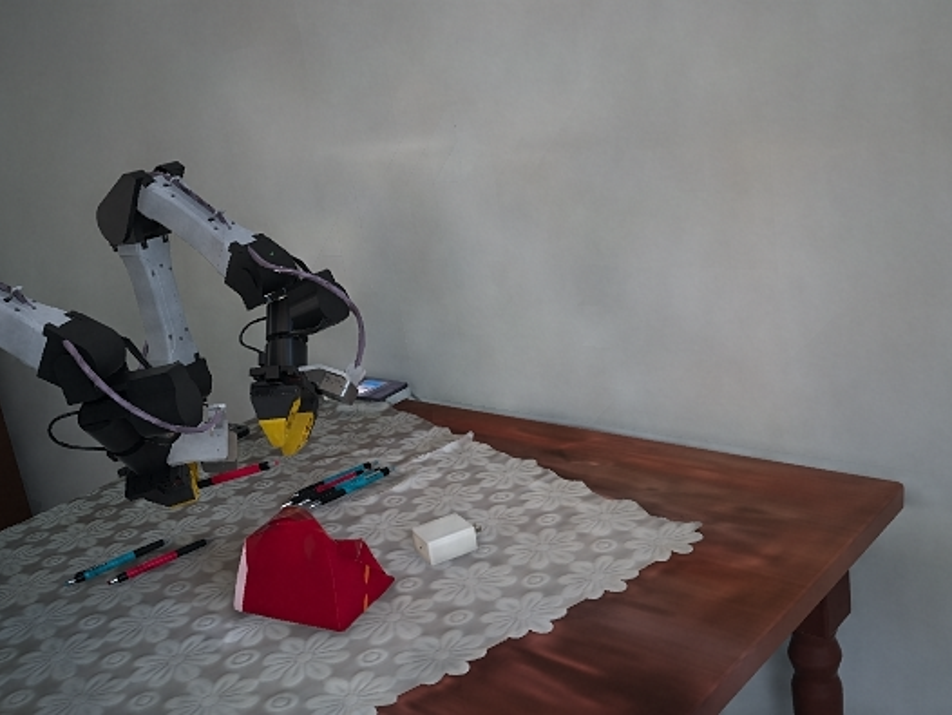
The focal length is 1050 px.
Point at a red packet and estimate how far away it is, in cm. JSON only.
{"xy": [308, 594], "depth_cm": 109.8}
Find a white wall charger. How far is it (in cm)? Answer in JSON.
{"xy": [438, 540], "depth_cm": 117.2}
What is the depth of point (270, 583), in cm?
112.7
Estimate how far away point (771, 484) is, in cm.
124.2
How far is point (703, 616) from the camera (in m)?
1.000
